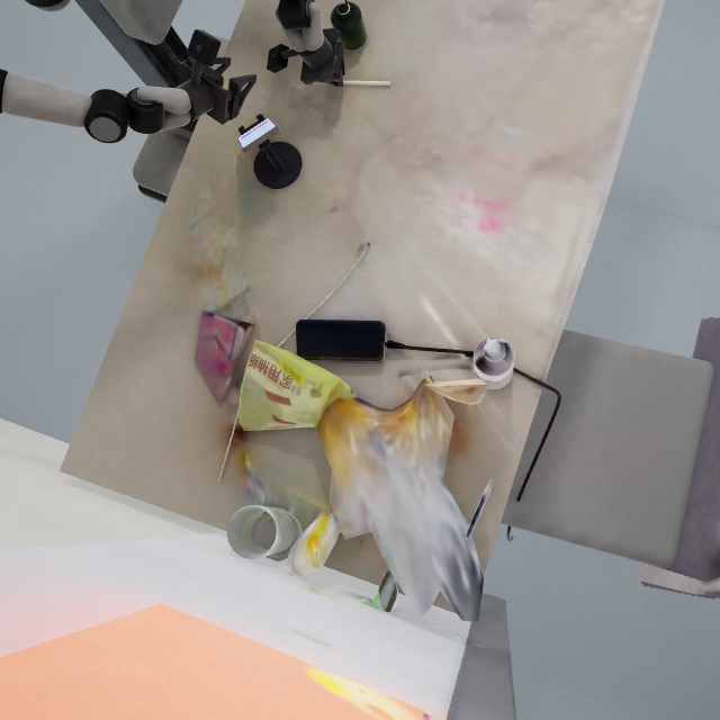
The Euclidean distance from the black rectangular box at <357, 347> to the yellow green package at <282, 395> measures 16 centimeters.
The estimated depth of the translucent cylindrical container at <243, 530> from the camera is 152 centimeters.
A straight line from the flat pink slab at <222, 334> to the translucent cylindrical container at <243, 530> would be 38 centimeters long.
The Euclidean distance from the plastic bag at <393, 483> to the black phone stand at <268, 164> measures 68 centimeters.
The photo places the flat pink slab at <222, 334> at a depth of 165 centimeters.
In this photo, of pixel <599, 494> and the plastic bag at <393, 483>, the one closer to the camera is the plastic bag at <393, 483>.
